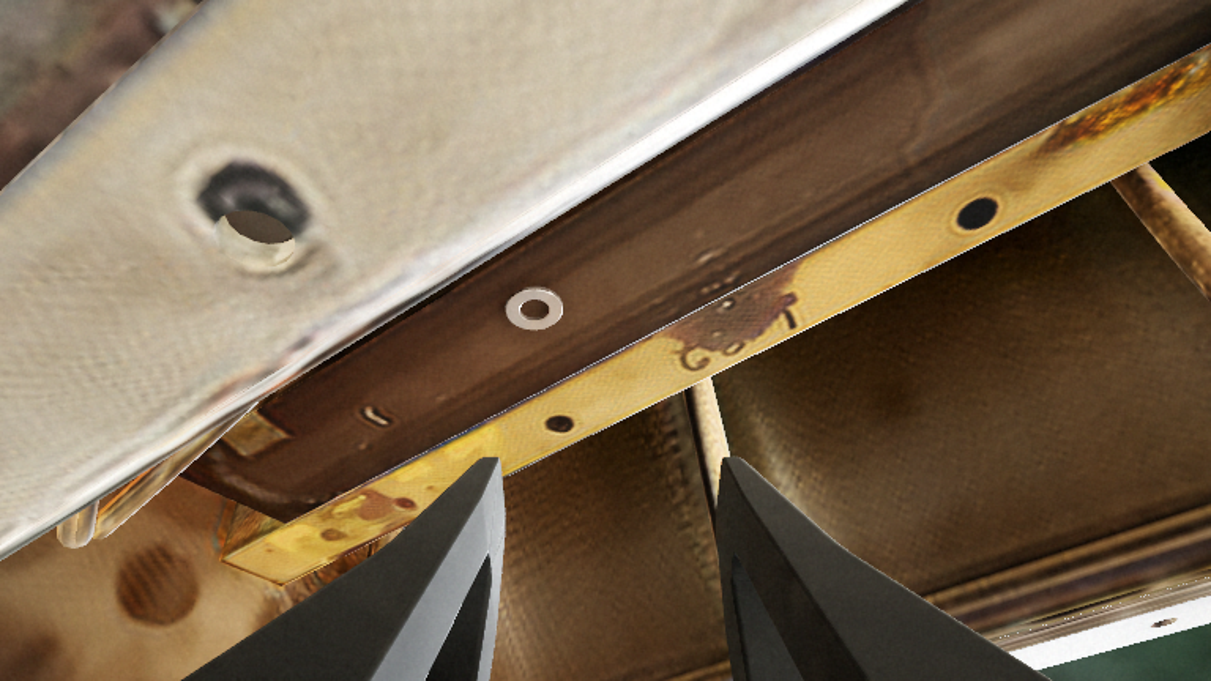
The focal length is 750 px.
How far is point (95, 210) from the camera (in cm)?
9.2
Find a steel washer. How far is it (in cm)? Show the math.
Position in the image: (517, 298)
Endpoints: (506, 308), (562, 308)
Size in the image = 562 - 506 = 56 px
True size ≈ 2.3 cm
Depth = focal length · true size / size in the image = 750 · 2.3 / 56 = 30.8 cm
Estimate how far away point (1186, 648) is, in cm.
100.5
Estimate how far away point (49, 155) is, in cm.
8.5
